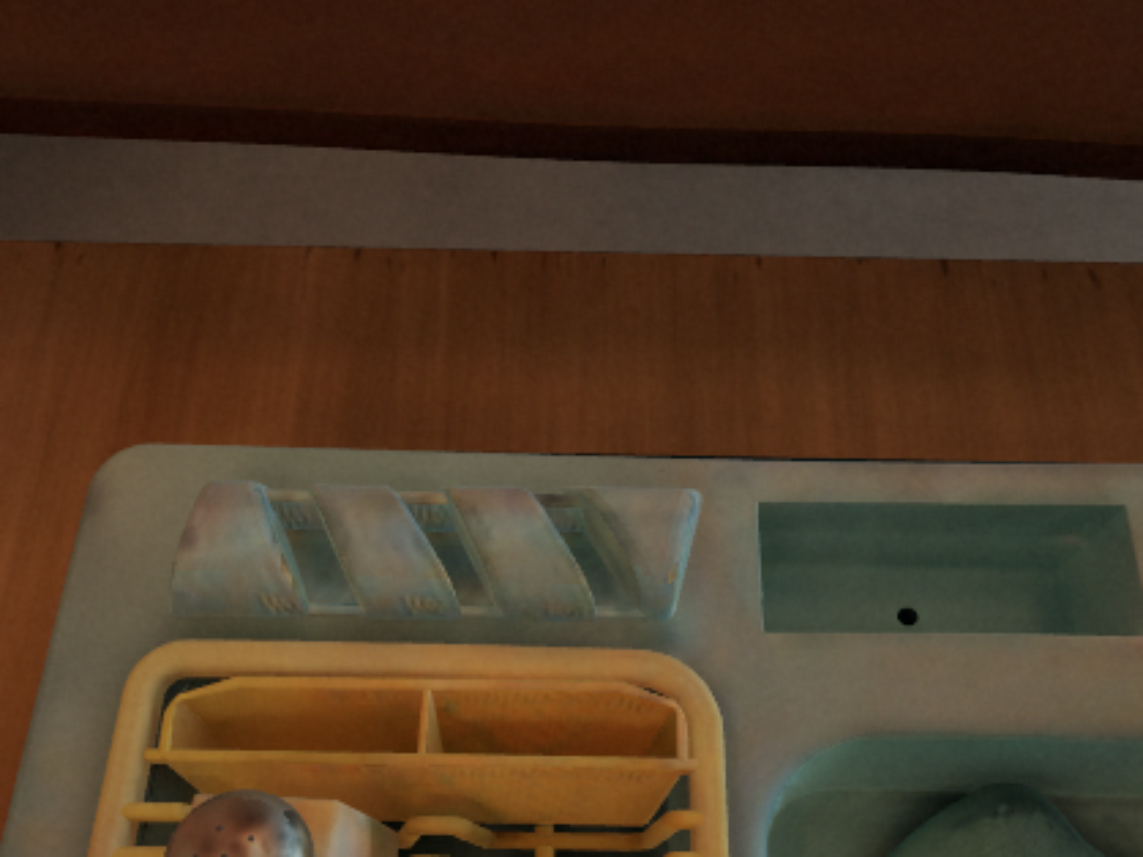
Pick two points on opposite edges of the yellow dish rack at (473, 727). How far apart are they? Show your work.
Actual size: about 13.1 cm
Edges: (112, 744), (728, 846)
Size in the image = sqrt((728 - 112)^2 + (846 - 744)^2) = 624 px
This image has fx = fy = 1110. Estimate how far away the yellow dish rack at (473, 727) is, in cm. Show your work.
Depth = focal length * actual size / size in the image = 1110 * 13.1 / 624 = 23.3 cm
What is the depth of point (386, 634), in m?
0.255
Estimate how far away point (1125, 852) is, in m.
0.298
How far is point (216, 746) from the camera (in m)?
0.258
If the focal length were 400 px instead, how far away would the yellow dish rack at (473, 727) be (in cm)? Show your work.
Depth = focal length * actual size / size in the image = 400 * 13.1 / 624 = 8.4 cm
